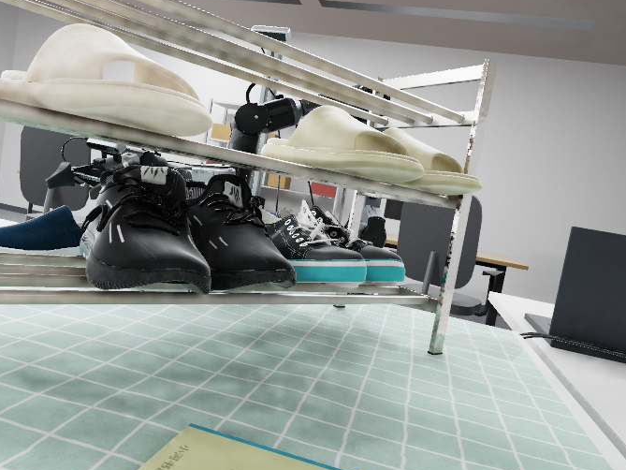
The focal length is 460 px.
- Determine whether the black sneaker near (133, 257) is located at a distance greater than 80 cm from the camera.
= No.
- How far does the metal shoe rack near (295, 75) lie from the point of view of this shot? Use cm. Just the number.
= 53.2
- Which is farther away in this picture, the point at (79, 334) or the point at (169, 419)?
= point at (79, 334)
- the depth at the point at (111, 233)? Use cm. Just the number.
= 42.0
